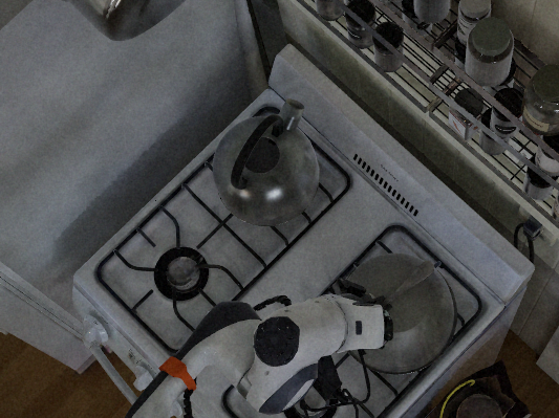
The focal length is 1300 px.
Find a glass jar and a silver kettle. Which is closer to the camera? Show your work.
Glass jar: pixel (492, 50), depth ≈ 153.6 cm
Silver kettle: pixel (270, 147), depth ≈ 237.9 cm
Comparison: 153.6 < 237.9
Answer: glass jar
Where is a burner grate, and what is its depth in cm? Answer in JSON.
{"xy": [181, 187], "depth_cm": 238.6}
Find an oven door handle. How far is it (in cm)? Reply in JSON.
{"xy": [129, 393], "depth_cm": 246.4}
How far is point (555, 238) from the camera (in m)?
2.227
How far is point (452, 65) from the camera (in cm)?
164.3
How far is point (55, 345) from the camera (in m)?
2.927
